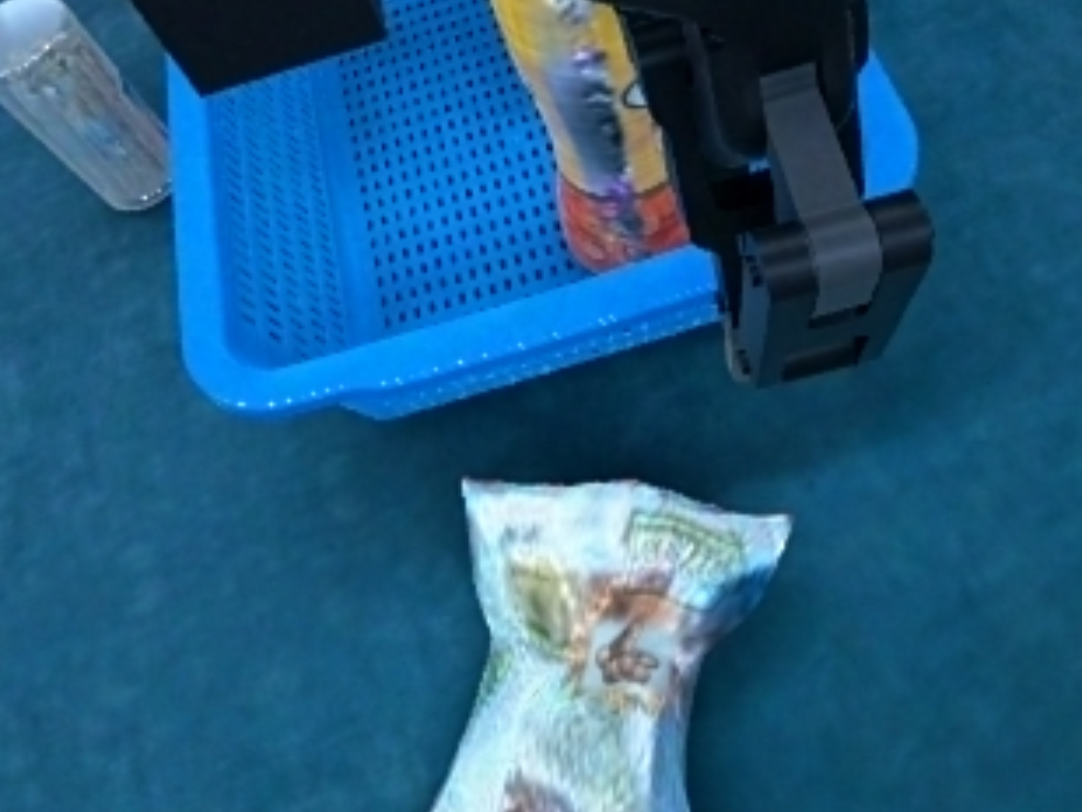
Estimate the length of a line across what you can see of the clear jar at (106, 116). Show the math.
True size ≈ 5.1 cm
Edges: (59, 157), (135, 92)
Size in pixels = √((135 - 59)² + (157 - 92)²) = 100 px
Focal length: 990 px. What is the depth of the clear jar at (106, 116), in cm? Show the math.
Depth = focal length · true size / size in pixels = 990 · 5.1 / 100 = 50.5 cm
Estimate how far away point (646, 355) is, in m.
0.435
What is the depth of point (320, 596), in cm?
41.6
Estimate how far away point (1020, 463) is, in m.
0.377
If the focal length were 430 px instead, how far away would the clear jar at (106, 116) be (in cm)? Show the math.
Depth = focal length · true size / size in pixels = 430 · 5.1 / 100 = 21.9 cm
